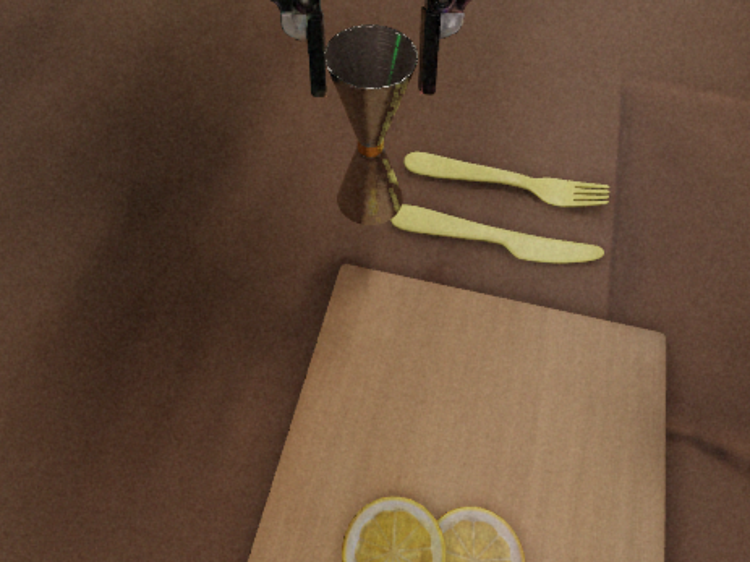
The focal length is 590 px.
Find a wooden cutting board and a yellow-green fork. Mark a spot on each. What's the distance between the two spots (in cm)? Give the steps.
Wooden cutting board: pixel (381, 408), depth: about 38.8 cm
Yellow-green fork: pixel (438, 169), depth: about 49.3 cm
Difference in the image plane: about 18.5 cm
Depth difference = 49.3 - 38.8 = 10.5 cm
Straight-line distance = sqrt(difference in the image plane^2 + depth difference^2) = sqrt(18.5^2 + 10.5^2) = 21.3 cm
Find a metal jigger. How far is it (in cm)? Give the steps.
Location: (370, 188)
Opposite edges: (370, 24), (370, 225)
Apparent size = 225 - 24 = 201 px
Actual size: about 12.2 cm
Distance = focal length * actual size / apparent size = 590 * 12.2 / 201 = 35.8 cm
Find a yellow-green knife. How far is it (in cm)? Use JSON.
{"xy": [577, 251], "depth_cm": 46.1}
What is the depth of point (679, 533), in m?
0.370
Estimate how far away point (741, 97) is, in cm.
55.2
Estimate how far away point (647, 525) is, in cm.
35.9
